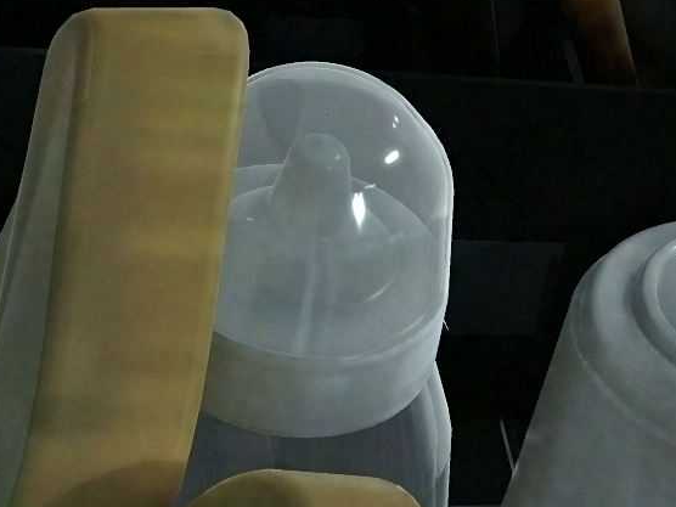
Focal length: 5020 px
Q1. Estimate depth: the point at (65, 238).
A1. Roughly 98.4 centimeters.

Q2. Estimate depth: the tan board at pixel (32, 424).
A2. Roughly 98.0 centimeters.

Q3. Estimate depth: the point at (67, 438).
A3. Roughly 98.0 centimeters.

Q4. Estimate depth: the point at (207, 333).
A4. Roughly 98.8 centimeters.

Q5. Estimate depth: the point at (131, 46).
A5. Roughly 100.3 centimeters.

Q6. Estimate depth: the point at (254, 400).
A6. Roughly 104.0 centimeters.

Q7. distance from the point at (67, 438) to the point at (85, 117)?
A7. Roughly 6.4 centimeters.

